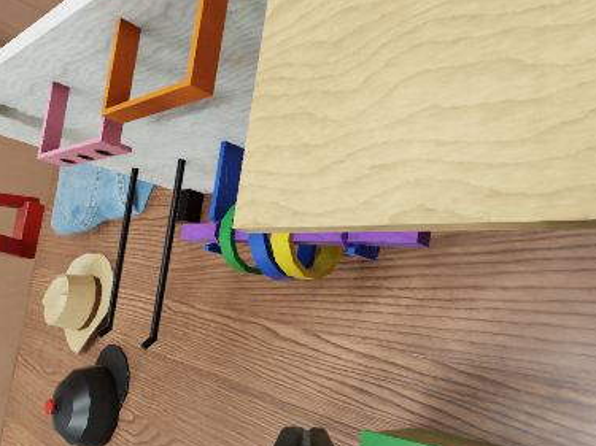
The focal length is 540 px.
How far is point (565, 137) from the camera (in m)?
0.113
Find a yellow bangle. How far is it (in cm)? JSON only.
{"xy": [334, 256], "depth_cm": 41.5}
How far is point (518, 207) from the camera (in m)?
0.117
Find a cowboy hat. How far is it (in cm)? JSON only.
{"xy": [75, 292], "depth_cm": 79.1}
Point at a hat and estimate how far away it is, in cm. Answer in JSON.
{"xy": [72, 411], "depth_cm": 71.3}
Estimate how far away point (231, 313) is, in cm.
60.3
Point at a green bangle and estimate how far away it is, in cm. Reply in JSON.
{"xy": [224, 237], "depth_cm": 42.6}
